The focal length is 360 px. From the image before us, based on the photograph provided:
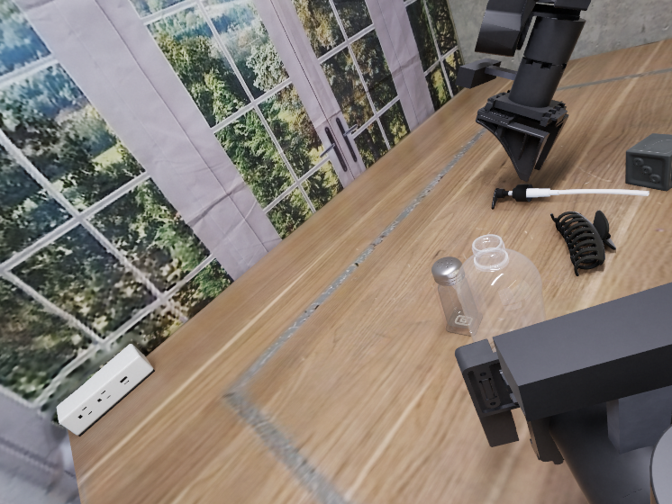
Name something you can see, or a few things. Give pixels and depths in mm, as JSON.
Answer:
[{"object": "dark gray block", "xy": [666, 156], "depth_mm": 465}, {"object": "black pump nozzle", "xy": [525, 191], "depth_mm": 576}, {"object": "black hair clip", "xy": [602, 225], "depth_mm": 439}, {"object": "white box", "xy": [104, 393], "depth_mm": 596}]

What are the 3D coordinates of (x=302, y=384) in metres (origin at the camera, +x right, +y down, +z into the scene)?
(-0.045, 0.178, 0.481)

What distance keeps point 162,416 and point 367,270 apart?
392 millimetres

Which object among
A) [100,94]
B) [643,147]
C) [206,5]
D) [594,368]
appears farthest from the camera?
[206,5]

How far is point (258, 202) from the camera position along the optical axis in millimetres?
803

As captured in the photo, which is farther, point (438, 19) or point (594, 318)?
point (438, 19)

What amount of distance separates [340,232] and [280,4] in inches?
20.13

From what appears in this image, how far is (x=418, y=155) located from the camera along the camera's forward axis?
941 mm

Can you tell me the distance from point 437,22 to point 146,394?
1.28 meters

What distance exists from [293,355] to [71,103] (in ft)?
1.68

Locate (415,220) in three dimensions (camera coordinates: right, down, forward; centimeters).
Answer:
(15.4, -6.2, 69.3)

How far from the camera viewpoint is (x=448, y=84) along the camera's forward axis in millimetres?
1222

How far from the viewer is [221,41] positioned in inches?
27.46

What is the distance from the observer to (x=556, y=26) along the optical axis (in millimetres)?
438

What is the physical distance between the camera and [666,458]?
0.10 m

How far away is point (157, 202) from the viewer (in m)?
0.66

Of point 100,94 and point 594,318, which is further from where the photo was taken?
point 100,94

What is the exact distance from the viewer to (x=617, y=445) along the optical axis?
161mm
